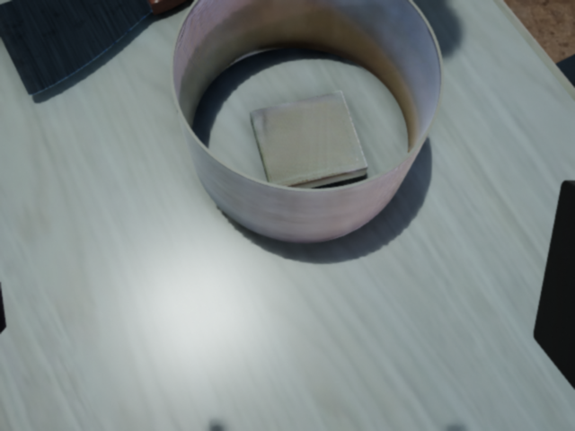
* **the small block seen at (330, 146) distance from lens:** 28.6cm.
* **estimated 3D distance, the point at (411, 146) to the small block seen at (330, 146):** 4.1cm.
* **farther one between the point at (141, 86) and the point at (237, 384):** The point at (141, 86).
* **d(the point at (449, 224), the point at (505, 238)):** 2.8cm.
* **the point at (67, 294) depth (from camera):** 27.0cm.
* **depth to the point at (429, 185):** 29.2cm.
